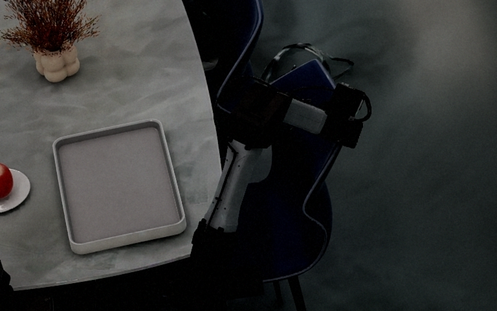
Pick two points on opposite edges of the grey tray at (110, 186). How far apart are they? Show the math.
Real span ≈ 26.7 cm
Edges: (61, 197), (174, 173)
Span in pixels = sqrt((174 - 61)^2 + (197 - 173)^2) = 116 px
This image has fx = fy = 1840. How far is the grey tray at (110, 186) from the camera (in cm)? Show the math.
Depth = focal length * real span / span in pixels = 1840 * 26.7 / 116 = 423.5 cm
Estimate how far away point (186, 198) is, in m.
4.239
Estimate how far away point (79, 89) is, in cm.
459.2
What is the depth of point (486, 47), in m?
5.734
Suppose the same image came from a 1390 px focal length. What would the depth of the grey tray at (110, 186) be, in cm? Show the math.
Depth = focal length * real span / span in pixels = 1390 * 26.7 / 116 = 319.9 cm
